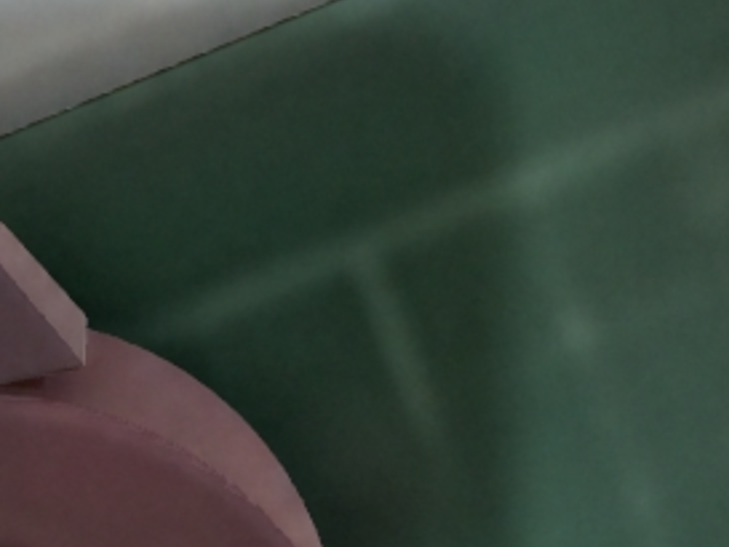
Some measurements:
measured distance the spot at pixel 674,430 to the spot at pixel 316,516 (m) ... 0.02
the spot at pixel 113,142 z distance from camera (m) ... 0.11
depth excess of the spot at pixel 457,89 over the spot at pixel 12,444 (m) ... 0.02
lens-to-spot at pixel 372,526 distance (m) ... 0.12
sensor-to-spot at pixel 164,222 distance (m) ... 0.11
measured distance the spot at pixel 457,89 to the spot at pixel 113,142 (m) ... 0.02
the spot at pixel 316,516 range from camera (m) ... 0.12
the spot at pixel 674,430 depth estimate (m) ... 0.12
